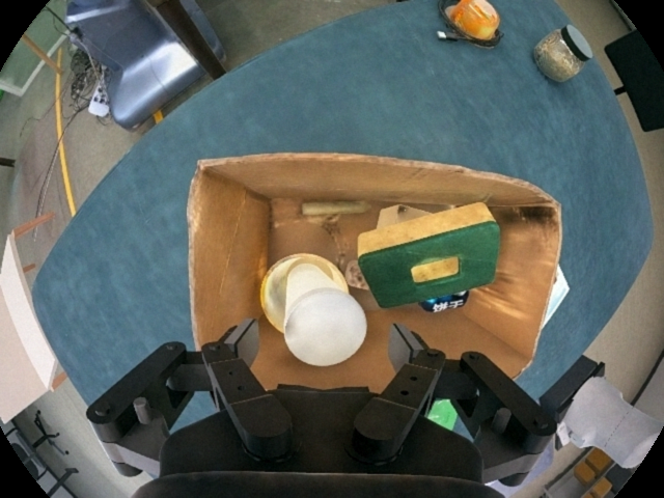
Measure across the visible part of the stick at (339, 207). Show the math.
Actual size ≈ 7.2 cm
Endpoints: (301, 209), (371, 206)
Size in pixels = √((371 - 301)² + (209 - 206)²) = 70 px
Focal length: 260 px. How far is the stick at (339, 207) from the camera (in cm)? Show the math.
Distance from the camera = focal length × actual size / size in pixels = 260 × 7.2 / 70 = 26.7 cm
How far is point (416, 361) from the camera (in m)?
0.093
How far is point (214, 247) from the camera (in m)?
0.151
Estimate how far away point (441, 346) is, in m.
0.191
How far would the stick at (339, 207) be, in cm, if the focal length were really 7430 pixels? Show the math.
Distance from the camera = focal length × actual size / size in pixels = 7430 × 7.2 / 70 = 764.2 cm
